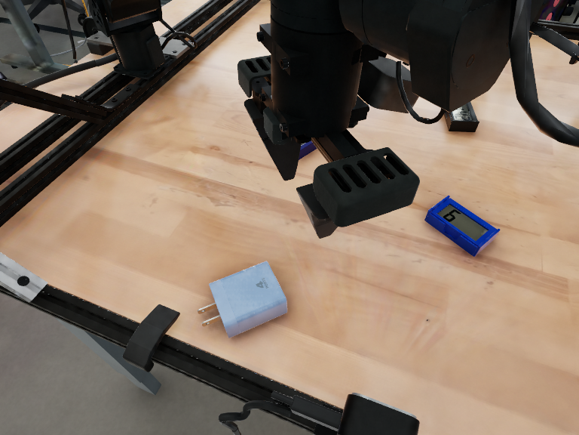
Q1. Tell me the distance from the viewpoint to the light blue block at (245, 297). Report lengths in cm.
A1. About 31.1 cm from the camera.

Q2. Tell me the distance from the viewpoint to the surface at (87, 66). Report lengths in cm.
A2. About 57.4 cm from the camera.

Q3. Tell me the distance from the viewpoint to the surface at (203, 343). Report lengths in cm.
A3. About 31.4 cm from the camera.

Q4. Tell me the distance from the viewpoint to the surface at (215, 349). Report lengths in cm.
A4. About 31.1 cm from the camera.

Q5. Tell me the distance from the viewpoint to the surface at (301, 68). Report lengths in cm.
A5. About 20.3 cm from the camera.

Q6. Tell me the distance from the viewpoint to the surface at (155, 195). Report lengths in cm.
A6. About 43.0 cm from the camera.

Q7. Which object has the greater depth, the surface at (26, 353) or the surface at (556, 233)?
A7. The farther one is the surface at (26, 353).

